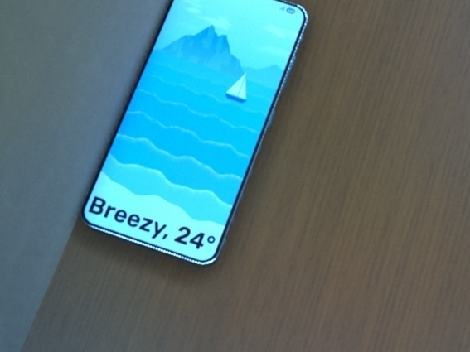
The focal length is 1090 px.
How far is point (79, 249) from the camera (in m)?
0.529
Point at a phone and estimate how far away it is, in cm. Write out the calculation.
Position in the image: (199, 108)
Edge pixels: (130, 92), (262, 143)
Apparent size = √((262 - 130)² + (143 - 92)²) = 142 px
True size ≈ 7.2 cm
Distance from the camera = focal length × true size / apparent size = 1090 × 7.2 / 142 = 55.3 cm
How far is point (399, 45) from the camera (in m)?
0.576
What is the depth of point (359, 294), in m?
0.532
